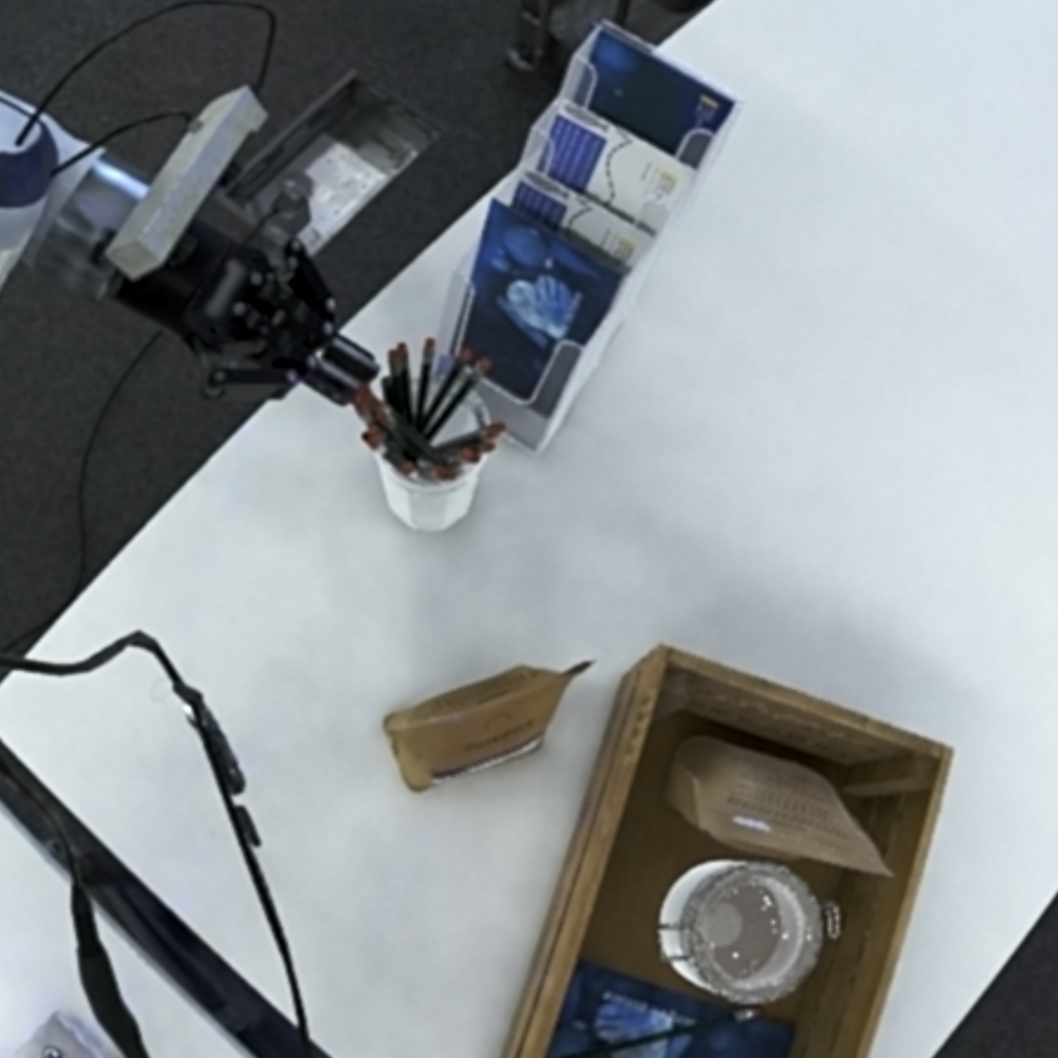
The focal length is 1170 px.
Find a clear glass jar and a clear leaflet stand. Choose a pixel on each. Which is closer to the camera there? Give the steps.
Clear glass jar: pixel (756, 938), depth ≈ 75.7 cm
Clear leaflet stand: pixel (520, 426), depth ≈ 88.2 cm
Comparison: 75.7 < 88.2
Closer to the camera: clear glass jar
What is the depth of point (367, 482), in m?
0.897
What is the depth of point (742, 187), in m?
0.944
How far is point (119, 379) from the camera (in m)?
1.655
